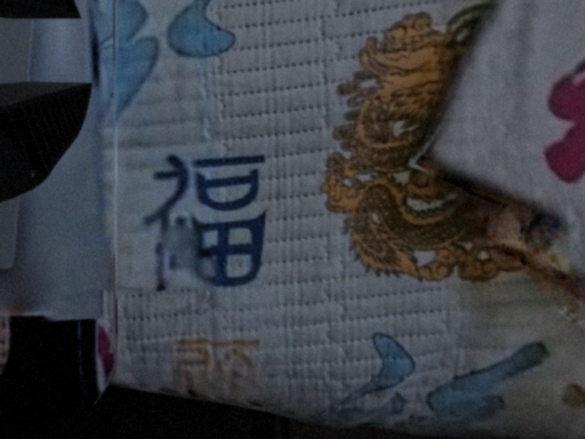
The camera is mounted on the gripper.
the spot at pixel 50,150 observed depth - 15.2 cm.
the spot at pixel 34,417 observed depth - 29.9 cm.
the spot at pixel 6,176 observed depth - 13.0 cm.
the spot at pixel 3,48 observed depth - 28.2 cm.
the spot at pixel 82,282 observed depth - 29.2 cm.
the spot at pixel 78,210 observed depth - 29.1 cm.
